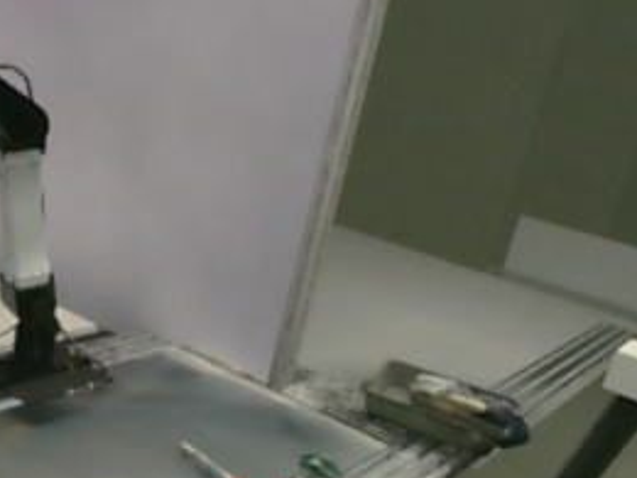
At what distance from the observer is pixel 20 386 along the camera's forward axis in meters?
1.20

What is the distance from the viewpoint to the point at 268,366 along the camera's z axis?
1.45 m

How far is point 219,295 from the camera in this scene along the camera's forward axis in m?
1.49

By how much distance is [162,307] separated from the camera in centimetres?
154.8

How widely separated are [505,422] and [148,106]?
2.596ft

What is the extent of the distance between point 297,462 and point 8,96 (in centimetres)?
61.8

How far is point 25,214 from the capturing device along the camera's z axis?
1.17 m

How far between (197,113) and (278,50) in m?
0.18

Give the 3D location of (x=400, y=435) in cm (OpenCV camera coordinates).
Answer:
(12.5, 30.6, 137.5)

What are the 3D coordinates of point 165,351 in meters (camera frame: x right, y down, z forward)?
(-0.263, 0.192, 1.475)

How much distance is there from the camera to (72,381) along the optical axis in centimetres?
125.9

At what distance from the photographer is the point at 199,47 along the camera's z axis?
146.8cm

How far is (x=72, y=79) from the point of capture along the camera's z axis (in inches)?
63.46

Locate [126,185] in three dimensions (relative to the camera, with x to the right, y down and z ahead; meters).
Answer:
(-0.348, -0.098, 1.568)

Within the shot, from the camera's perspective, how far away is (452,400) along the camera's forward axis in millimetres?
1439
